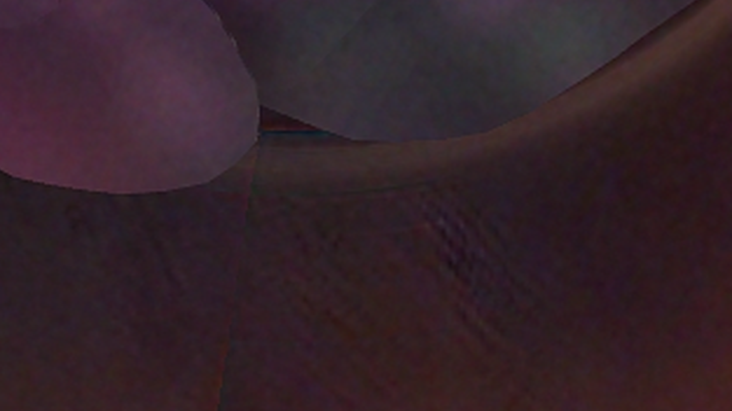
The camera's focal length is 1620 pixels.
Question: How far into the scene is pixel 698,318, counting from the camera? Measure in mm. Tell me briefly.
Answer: Around 221 mm.

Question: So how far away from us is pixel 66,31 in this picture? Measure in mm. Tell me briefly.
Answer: Depth: 215 mm.

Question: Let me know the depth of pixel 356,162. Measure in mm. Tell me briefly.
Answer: About 278 mm from the camera.

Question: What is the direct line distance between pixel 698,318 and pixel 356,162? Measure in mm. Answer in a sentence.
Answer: My estimate is 77 mm.

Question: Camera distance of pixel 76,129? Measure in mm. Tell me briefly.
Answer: Depth: 220 mm.

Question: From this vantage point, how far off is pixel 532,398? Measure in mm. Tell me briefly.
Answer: Roughly 226 mm from the viewpoint.

